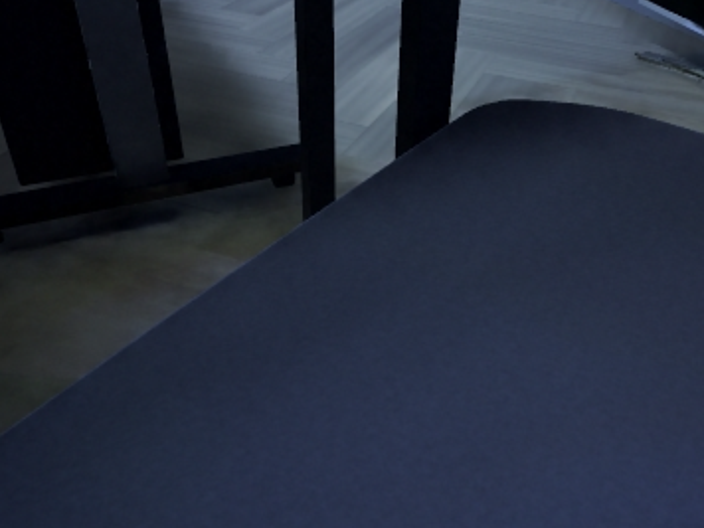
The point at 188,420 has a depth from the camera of 25.9 cm.
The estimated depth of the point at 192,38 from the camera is 193.6 cm.
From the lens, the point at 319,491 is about 22.6 cm away.
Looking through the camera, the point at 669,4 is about 187.6 cm away.
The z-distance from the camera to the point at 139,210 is 122.7 cm.
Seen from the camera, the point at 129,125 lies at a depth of 109.7 cm.
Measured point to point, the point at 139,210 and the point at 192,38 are 87.5 cm apart.
